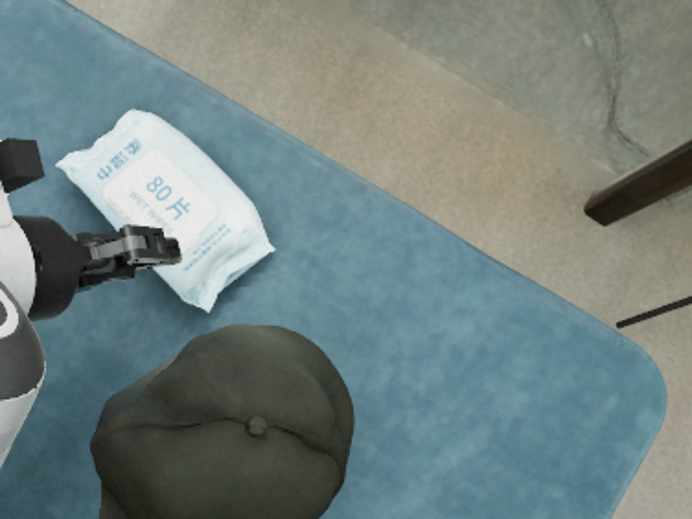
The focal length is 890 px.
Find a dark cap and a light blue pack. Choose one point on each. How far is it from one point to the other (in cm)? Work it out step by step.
Dark cap: at (214, 483), depth: about 56.5 cm
Light blue pack: at (157, 162), depth: about 85.0 cm
Difference in the image plane: about 26.6 cm
Depth difference = 85.0 - 56.5 = 28.5 cm
Straight-line distance = sqrt(difference in the image plane^2 + depth difference^2) = sqrt(26.6^2 + 28.5^2) = 39.0 cm
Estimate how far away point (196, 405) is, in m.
0.59
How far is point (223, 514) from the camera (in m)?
0.57
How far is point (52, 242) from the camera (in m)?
0.60
